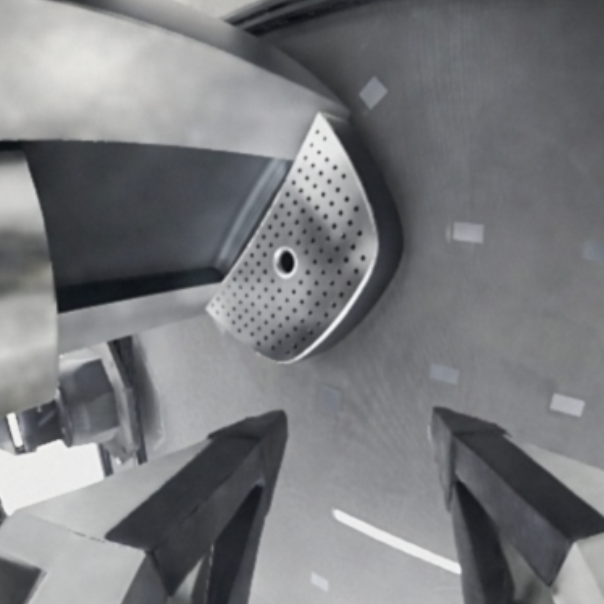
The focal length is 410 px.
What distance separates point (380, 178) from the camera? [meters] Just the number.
0.254
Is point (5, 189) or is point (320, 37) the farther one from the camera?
point (320, 37)
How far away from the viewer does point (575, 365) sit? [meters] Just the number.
0.195
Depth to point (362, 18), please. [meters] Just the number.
0.250
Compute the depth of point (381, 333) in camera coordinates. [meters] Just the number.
0.278
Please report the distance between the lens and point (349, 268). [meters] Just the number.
0.248
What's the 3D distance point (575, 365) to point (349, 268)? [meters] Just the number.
0.146
